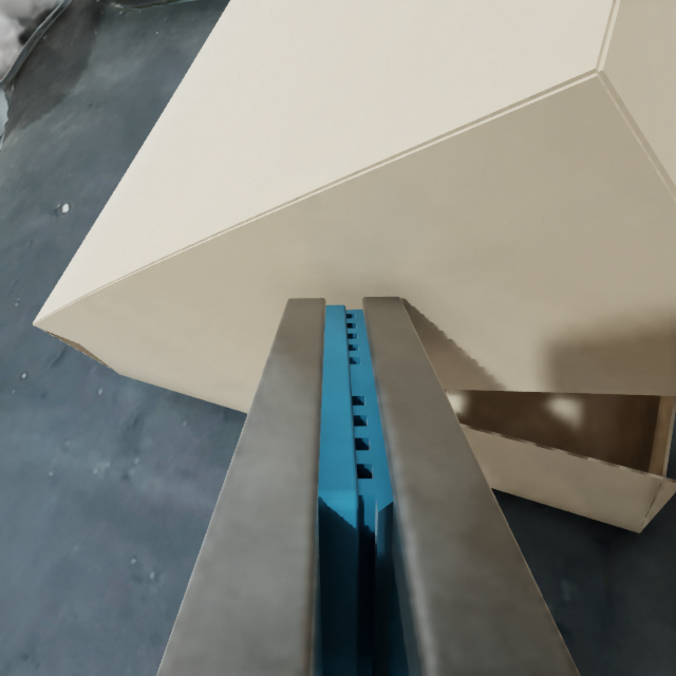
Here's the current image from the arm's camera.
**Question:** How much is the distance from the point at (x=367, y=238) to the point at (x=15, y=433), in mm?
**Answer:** 281 mm.

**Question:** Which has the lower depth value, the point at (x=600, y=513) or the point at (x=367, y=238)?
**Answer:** The point at (x=367, y=238).

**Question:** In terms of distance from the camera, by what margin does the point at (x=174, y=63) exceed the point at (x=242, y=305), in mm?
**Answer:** 284 mm.

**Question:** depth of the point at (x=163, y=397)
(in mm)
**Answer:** 266 mm.

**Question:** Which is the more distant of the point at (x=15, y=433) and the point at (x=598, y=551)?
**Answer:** The point at (x=15, y=433).

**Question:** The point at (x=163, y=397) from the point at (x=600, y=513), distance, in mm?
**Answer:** 195 mm.

